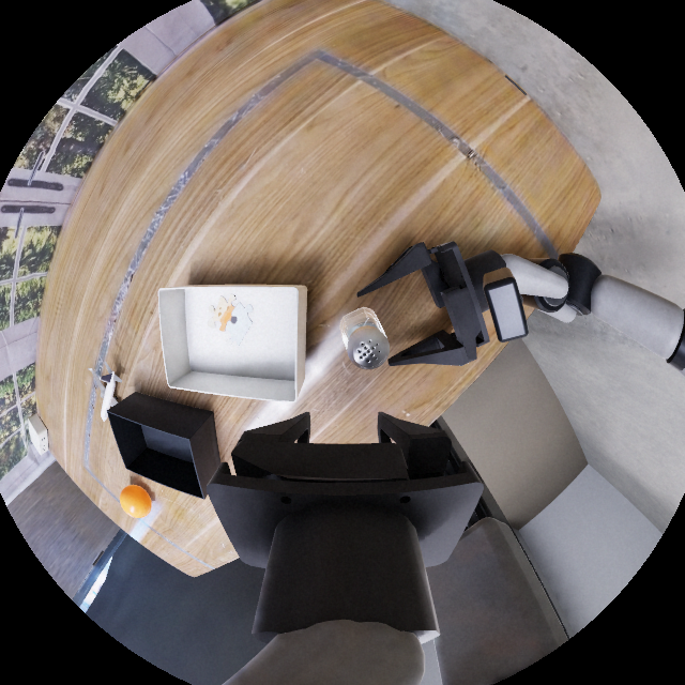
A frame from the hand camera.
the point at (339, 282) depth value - 287 mm
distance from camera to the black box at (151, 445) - 344 mm
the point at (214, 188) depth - 256 mm
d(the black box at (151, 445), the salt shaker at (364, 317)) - 428 mm
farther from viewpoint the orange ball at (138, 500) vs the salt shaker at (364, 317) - The orange ball
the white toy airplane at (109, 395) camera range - 306 mm
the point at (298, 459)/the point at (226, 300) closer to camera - The point at (298, 459)
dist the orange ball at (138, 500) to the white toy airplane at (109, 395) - 238 mm
